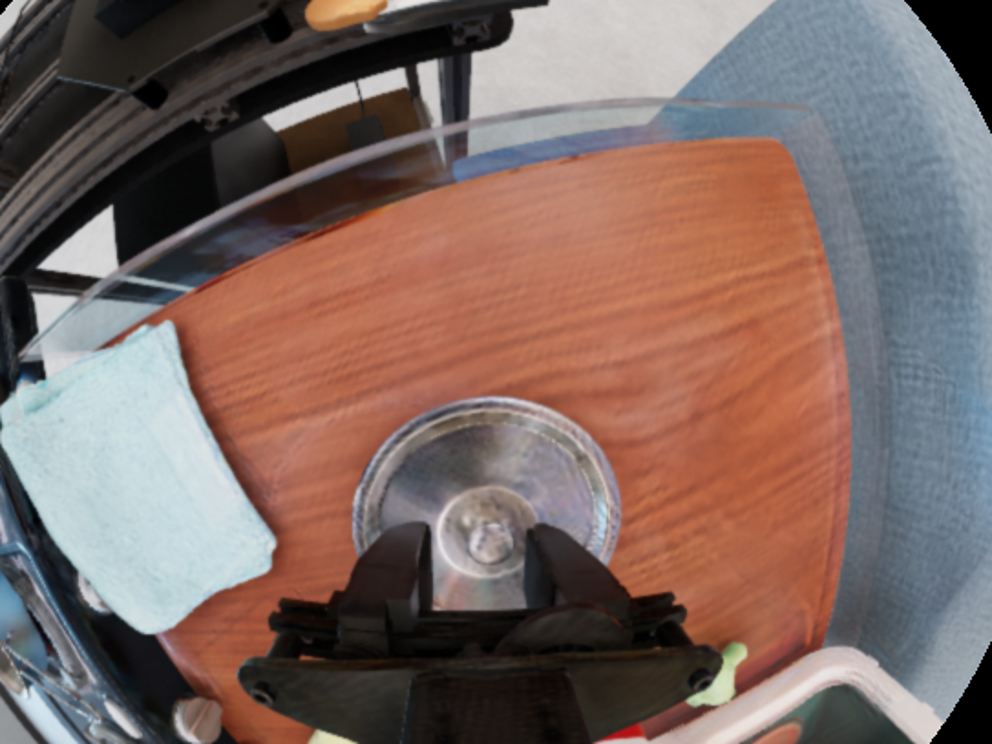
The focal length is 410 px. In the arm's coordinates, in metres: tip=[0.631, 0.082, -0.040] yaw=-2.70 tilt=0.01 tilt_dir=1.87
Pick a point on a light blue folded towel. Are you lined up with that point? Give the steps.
Light blue folded towel: pixel (136, 467)
Going straight down, the gripper lands at: (478, 546)
Gap right in the image ≈ -0.140 m
Gap up in the image ≈ 0.021 m
Image right, in the arm's axes = (cos(yaw), sin(yaw)) = (cos(-2.70), sin(-2.70)) = (-0.904, -0.427)
Image up, in the arm's axes = (-sin(yaw), cos(yaw)) = (0.427, -0.904)
Move = gap right × image right + gap up × image up = -0.140 × (-0.904, -0.427) + 0.021 × (0.427, -0.904) = (0.136, 0.041) m
Target = tip + move = (0.631, 0.082) + (0.136, 0.041) = (0.767, 0.123) m
Length of the move = √(0.136² + 0.041²) = 0.142 m
Lined up (within 0.02 m)? 0.142 ≥ 0.02, so no
